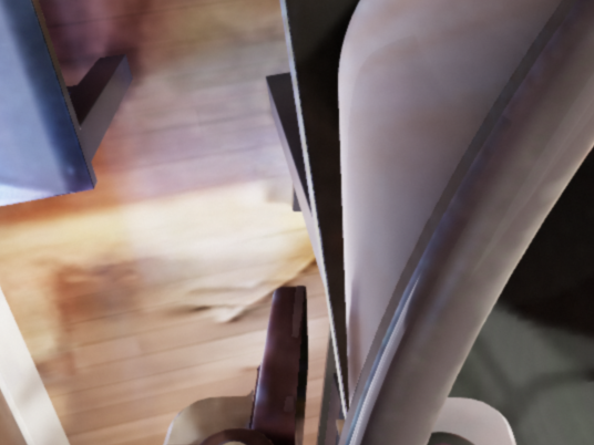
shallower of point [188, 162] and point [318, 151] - Point [318, 151]
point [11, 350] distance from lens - 119.3 centimeters
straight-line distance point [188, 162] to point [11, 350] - 49.6 centimeters
